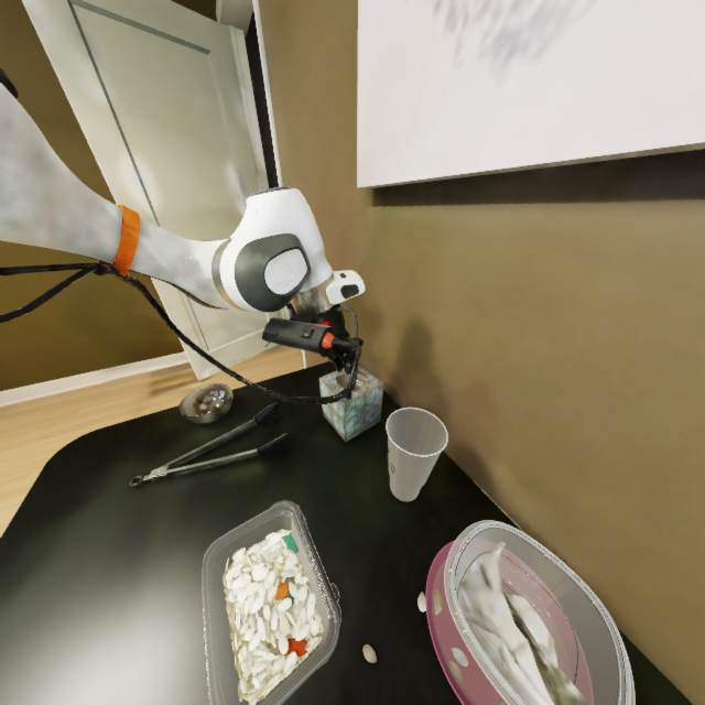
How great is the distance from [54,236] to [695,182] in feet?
1.711

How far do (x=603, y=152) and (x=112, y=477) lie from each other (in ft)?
2.913

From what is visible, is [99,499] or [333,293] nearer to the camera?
[333,293]

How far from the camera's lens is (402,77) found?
34.8cm

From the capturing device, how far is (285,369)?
2.003 metres

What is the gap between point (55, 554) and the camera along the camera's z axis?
0.386 metres

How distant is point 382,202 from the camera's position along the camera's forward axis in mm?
517

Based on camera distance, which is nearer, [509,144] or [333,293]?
[509,144]

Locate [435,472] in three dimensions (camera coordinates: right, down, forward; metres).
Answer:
(0.178, 0.256, 0.503)

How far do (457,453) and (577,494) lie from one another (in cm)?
20.7

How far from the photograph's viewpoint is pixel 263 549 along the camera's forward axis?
37.0 centimetres

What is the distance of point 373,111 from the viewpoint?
416mm

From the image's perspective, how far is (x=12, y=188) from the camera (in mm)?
144

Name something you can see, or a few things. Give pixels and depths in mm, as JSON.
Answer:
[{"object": "shiny round bowl", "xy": [198, 398], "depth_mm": 649}, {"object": "tall plastic cup", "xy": [418, 426], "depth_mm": 438}, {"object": "clear plastic box", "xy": [215, 624], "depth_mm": 284}]

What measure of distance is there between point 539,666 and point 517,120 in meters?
0.605

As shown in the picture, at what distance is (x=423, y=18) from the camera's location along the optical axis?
0.300 meters

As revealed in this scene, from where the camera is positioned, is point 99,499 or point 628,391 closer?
point 628,391

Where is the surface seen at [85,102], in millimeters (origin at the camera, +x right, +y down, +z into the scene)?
(-1198, -1119, 1055)
